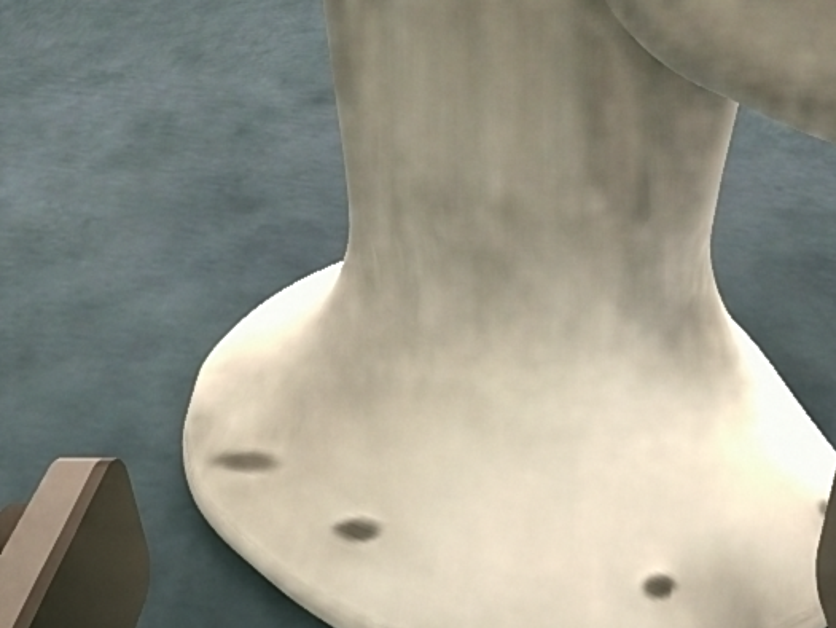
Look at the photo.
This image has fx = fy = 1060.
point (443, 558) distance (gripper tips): 5.1 centimetres.
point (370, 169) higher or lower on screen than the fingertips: Higher.
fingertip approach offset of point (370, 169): 4.5 centimetres.
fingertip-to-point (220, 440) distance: 10.2 centimetres.
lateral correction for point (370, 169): Left.
